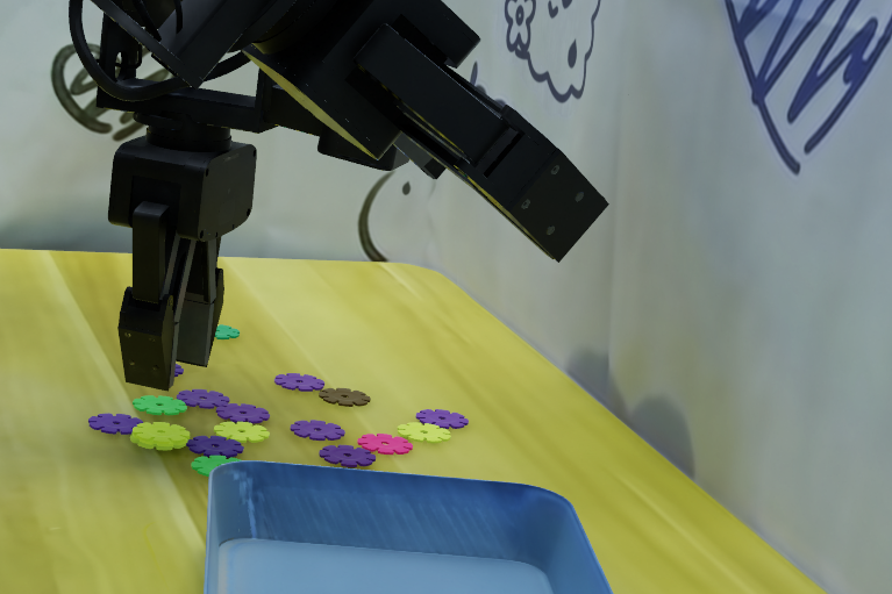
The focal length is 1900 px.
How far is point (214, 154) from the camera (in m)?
1.024
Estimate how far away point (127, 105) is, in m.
1.032
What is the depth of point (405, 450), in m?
1.107
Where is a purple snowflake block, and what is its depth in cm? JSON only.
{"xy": [337, 455], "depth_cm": 108.8}
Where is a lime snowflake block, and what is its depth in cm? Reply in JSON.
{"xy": [144, 429], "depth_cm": 108.2}
